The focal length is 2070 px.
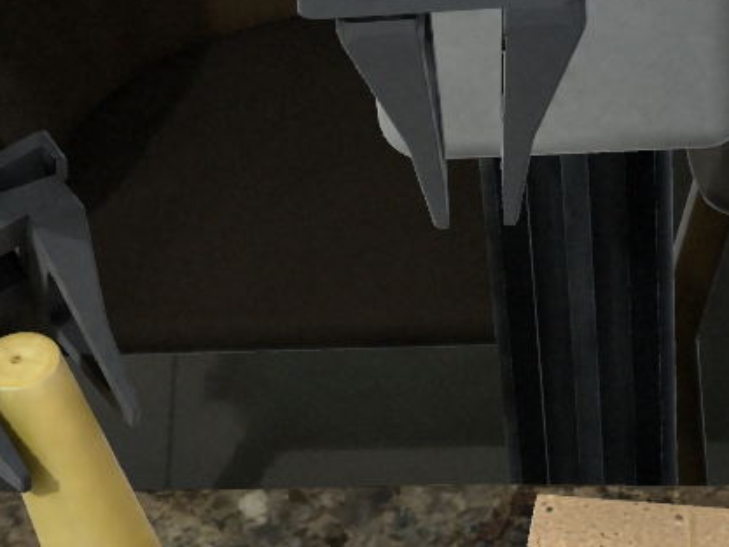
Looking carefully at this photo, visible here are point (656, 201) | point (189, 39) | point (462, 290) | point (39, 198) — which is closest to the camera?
point (39, 198)

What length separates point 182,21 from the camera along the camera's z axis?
6.336ft

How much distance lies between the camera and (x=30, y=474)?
0.72 m

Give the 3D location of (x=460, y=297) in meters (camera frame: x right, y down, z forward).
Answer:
(0.076, 0.019, 1.633)

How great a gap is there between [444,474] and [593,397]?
924 mm

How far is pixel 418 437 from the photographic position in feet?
7.05

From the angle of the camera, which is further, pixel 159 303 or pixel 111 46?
pixel 111 46

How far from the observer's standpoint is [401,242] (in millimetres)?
1693

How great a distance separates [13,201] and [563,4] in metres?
0.28

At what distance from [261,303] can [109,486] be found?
929 mm

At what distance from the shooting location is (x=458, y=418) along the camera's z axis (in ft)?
7.10

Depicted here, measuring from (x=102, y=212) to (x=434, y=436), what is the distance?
0.53 meters

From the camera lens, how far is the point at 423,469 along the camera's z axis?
6.934 ft

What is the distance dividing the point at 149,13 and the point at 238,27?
95 millimetres

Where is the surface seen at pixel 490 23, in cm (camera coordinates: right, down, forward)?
(5.4, -10.7, 88.9)

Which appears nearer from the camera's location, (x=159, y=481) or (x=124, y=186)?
(x=124, y=186)

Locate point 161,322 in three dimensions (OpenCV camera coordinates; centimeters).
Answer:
(-16.3, 3.9, 165.4)

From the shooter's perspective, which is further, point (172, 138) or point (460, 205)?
point (172, 138)

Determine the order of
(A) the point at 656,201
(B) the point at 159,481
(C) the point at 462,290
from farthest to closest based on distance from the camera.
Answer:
(B) the point at 159,481, (C) the point at 462,290, (A) the point at 656,201

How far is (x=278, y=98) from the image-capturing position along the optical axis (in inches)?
73.50

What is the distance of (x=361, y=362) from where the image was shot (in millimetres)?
2246

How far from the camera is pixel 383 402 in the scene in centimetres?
219.4

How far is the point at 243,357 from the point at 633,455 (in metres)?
1.07
